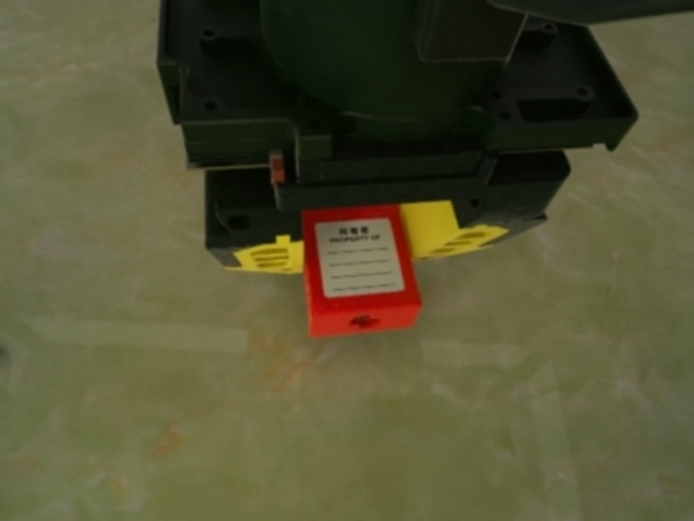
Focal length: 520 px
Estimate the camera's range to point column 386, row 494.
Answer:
~19.0 cm
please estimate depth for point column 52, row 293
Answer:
~22.0 cm
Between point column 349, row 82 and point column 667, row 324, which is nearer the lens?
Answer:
Point column 349, row 82
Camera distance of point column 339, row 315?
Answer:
~17.4 cm
